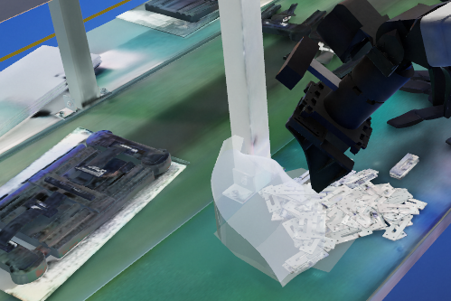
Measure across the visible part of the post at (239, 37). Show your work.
Actual size: about 5.6 cm
Endpoints: (222, 38), (261, 36)
Apparent size = sqrt((261 - 222)^2 + (38 - 36)^2) = 39 px
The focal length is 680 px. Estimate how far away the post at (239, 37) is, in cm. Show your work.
Depth = focal length * actual size / apparent size = 680 * 5.6 / 39 = 97.6 cm
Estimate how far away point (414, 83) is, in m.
1.253
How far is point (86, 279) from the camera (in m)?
0.950
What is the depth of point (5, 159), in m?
1.247
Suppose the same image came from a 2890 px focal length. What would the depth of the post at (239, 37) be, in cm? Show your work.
Depth = focal length * actual size / apparent size = 2890 * 5.6 / 39 = 415.0 cm
